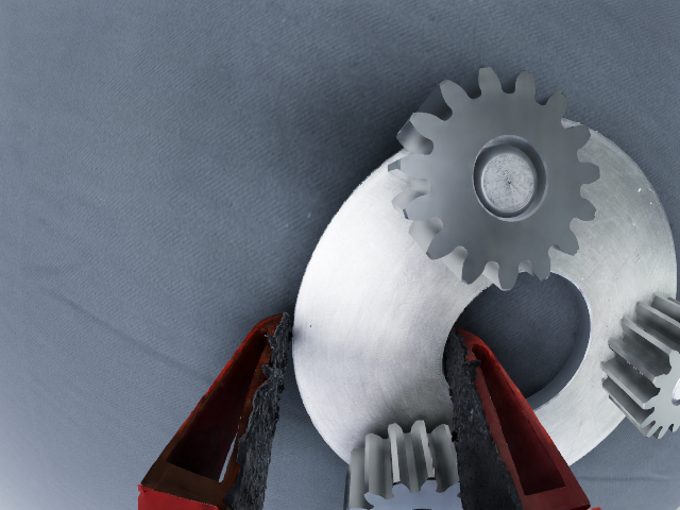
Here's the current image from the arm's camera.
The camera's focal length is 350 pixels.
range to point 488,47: 8.2 centimeters
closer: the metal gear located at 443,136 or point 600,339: the metal gear located at 443,136
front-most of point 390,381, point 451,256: point 451,256
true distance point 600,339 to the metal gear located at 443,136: 8.9 centimeters
